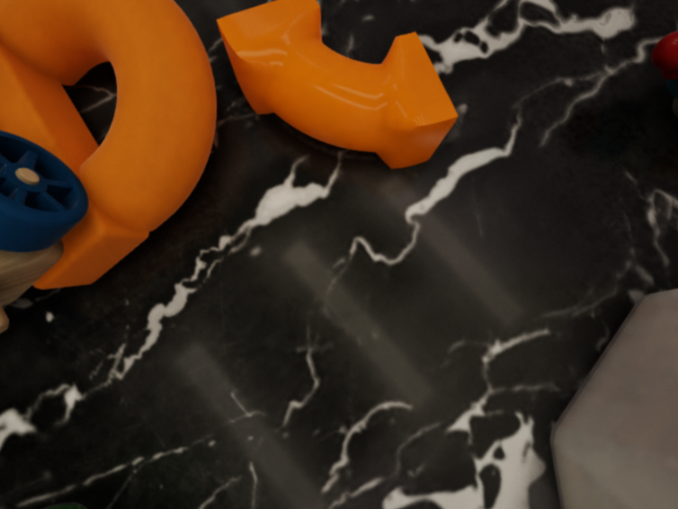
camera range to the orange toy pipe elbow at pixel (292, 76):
0.109 m
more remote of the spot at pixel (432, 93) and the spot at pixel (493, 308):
the spot at pixel (493, 308)
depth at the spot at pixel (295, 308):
0.125 m
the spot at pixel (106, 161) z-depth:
0.099 m
